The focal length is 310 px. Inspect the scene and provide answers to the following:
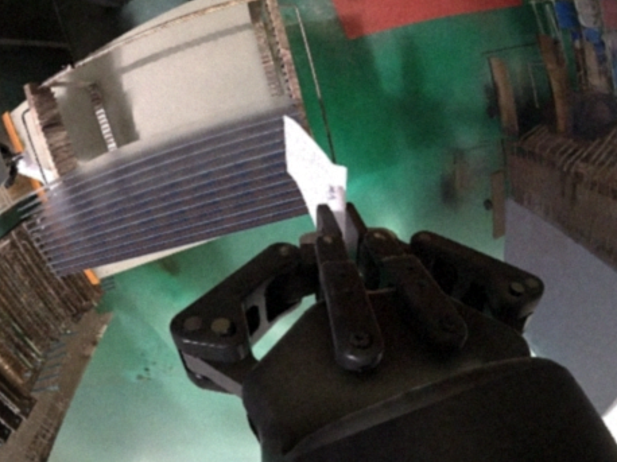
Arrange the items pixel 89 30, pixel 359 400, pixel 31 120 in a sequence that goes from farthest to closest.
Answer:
1. pixel 89 30
2. pixel 31 120
3. pixel 359 400

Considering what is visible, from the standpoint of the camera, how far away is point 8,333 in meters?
0.66

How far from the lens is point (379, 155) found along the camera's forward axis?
5.417 ft

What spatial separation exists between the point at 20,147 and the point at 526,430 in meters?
1.08

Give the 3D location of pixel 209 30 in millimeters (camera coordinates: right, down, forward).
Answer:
(-227, -474, 608)

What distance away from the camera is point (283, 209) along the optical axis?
0.44 meters

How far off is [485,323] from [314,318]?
0.05 meters

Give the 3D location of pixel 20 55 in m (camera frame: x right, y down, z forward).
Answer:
(-1.085, -0.658, 0.690)

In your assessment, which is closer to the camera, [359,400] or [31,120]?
[359,400]

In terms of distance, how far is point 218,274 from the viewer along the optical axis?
1856 mm

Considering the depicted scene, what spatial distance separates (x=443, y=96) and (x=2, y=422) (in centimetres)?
230.7

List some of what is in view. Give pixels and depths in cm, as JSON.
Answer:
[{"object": "rusty metal rack", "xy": [61, 150], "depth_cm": 50.8}, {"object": "paper sheet", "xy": [332, 183], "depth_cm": 16.2}]

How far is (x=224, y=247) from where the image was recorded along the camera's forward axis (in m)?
1.78

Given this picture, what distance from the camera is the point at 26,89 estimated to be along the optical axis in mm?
400

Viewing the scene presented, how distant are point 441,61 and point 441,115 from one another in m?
0.31

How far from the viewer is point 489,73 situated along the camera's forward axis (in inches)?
59.00

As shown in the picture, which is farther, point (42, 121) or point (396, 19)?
point (396, 19)

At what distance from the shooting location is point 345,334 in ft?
0.24
